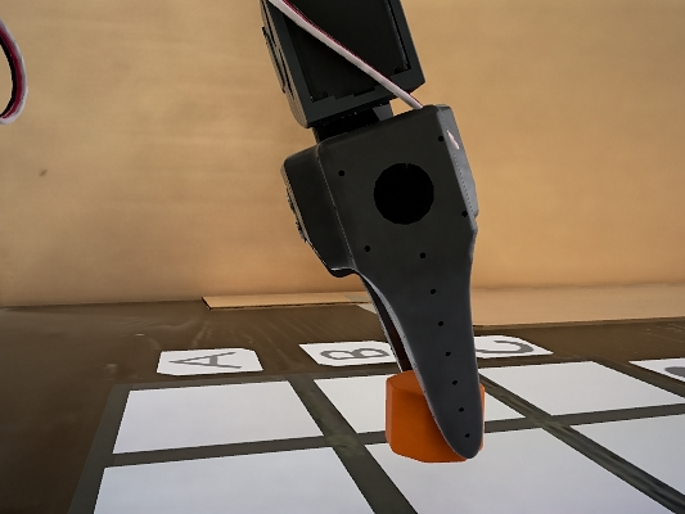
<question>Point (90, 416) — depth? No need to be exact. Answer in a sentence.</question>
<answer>Point (90, 416) lies at roughly 30 cm from the camera.</answer>
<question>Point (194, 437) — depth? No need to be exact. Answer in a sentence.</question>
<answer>Point (194, 437) lies at roughly 28 cm from the camera.</answer>
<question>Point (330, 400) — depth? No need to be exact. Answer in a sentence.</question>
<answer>Point (330, 400) lies at roughly 33 cm from the camera.</answer>
